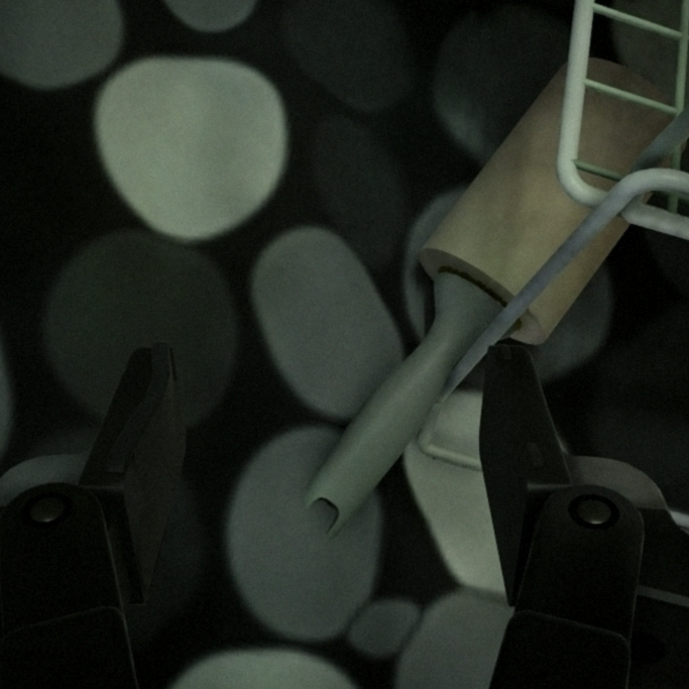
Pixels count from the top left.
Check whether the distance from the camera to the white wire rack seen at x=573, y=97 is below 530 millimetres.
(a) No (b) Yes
(b) Yes
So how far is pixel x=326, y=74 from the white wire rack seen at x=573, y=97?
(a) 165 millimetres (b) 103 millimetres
(a) 165 millimetres
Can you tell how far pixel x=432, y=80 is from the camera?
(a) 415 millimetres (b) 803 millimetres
(a) 415 millimetres
